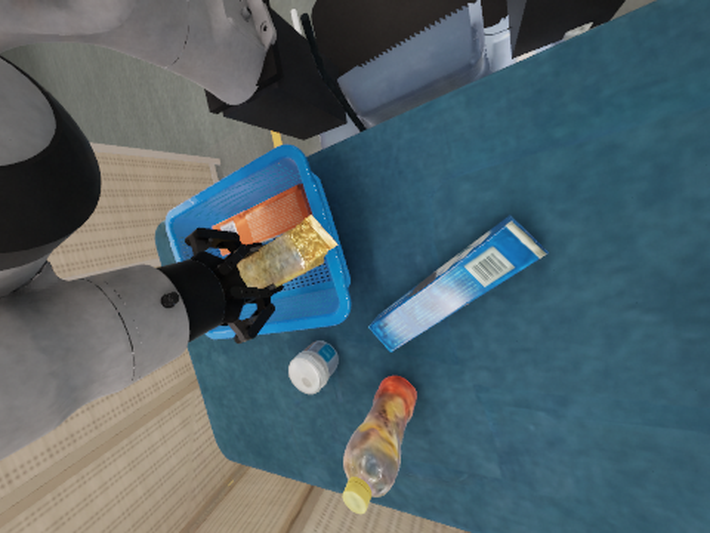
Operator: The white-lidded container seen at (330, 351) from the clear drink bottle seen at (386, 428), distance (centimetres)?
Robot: 17.7 centimeters
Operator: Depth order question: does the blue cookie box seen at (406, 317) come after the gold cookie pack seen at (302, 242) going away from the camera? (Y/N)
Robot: Y
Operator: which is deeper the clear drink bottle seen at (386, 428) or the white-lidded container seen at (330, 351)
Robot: The white-lidded container
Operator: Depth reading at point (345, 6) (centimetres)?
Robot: 92.2 centimeters
